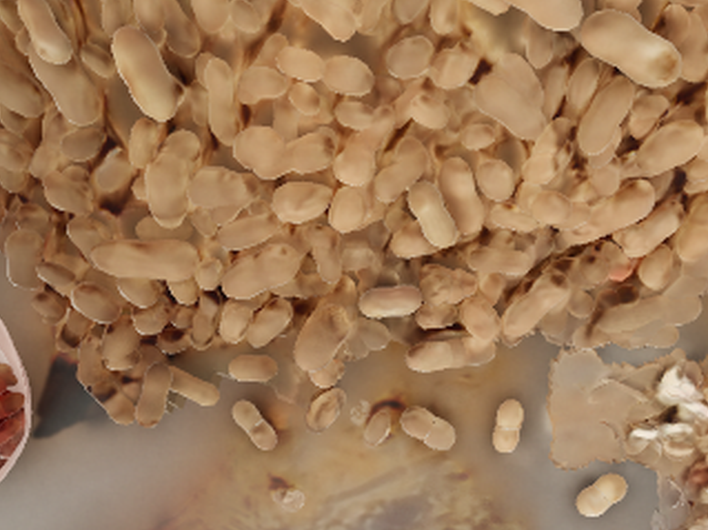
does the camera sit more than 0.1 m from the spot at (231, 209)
Yes.

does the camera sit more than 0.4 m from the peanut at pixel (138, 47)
No.

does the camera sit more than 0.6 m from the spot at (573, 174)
No.

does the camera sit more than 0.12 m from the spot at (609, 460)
Yes.

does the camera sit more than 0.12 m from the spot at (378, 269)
Yes.

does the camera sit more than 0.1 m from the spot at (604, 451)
Yes.

